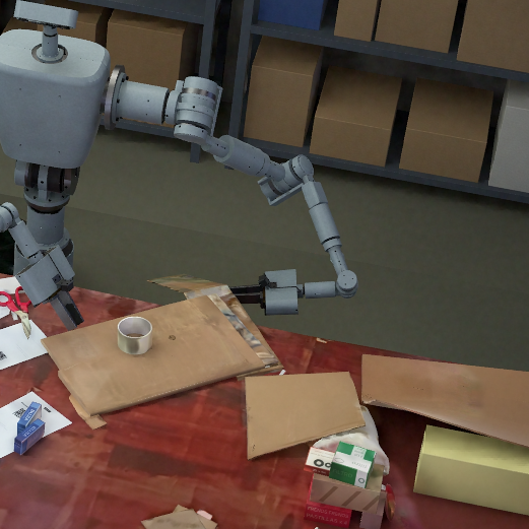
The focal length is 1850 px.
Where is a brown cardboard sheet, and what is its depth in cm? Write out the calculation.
Pixel: (302, 418)
Opposite edges: (246, 418), (362, 413)
Span in the image = sqrt((362 - 246)^2 + (418 - 413)^2) = 116 px
Physical span: about 27.3 cm
Depth = focal length * physical span / span in the image = 1850 * 27.3 / 116 = 435.4 cm
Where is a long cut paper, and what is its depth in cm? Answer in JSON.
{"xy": [10, 287], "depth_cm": 470.0}
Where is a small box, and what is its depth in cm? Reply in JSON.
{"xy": [372, 520], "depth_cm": 412.0}
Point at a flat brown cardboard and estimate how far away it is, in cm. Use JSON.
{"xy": [218, 336], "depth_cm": 458.8}
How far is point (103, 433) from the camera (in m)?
4.31
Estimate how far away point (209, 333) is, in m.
4.59
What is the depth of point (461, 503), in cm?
423.5
